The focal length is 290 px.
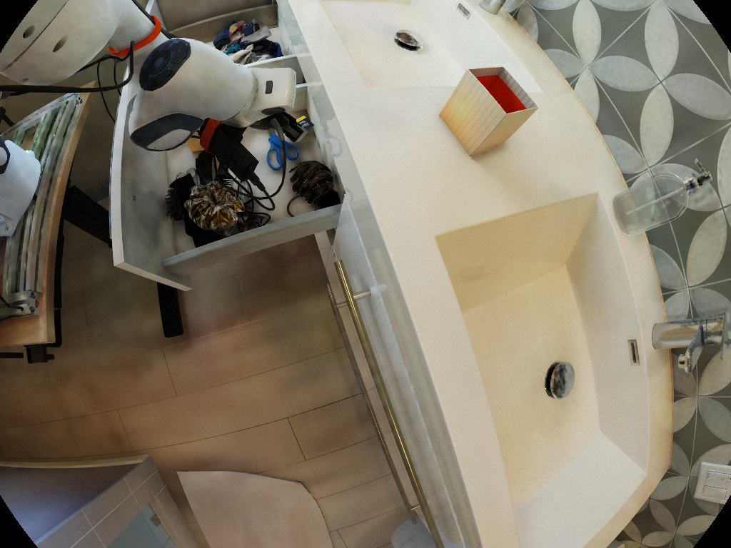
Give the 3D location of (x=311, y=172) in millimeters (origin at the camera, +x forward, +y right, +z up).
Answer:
(497, -96, 181)

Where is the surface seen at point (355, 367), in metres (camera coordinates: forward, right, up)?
(0.571, -0.019, -0.189)

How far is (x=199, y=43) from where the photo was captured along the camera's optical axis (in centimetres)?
21.6

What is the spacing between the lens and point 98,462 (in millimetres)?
731

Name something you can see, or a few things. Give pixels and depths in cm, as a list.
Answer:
- scrunchie (209, 214): 42.5 cm
- clear soap dispenser (665, 195): 24.7 cm
- small box (485, 120): 25.1 cm

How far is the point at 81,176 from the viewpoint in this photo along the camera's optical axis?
31.52 inches

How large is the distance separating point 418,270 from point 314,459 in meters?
1.062

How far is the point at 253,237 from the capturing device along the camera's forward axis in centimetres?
43.5

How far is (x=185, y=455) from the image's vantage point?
884 mm

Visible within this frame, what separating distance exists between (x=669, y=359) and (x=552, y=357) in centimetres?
28.7

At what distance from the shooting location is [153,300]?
38.82 inches

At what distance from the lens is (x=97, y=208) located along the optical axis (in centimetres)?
48.7

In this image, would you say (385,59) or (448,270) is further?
(385,59)

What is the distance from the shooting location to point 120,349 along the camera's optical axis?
2.989 feet

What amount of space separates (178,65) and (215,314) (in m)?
0.987

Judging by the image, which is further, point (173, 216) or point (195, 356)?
point (195, 356)

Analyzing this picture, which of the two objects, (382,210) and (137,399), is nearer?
(382,210)

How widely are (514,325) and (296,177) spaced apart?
450 mm
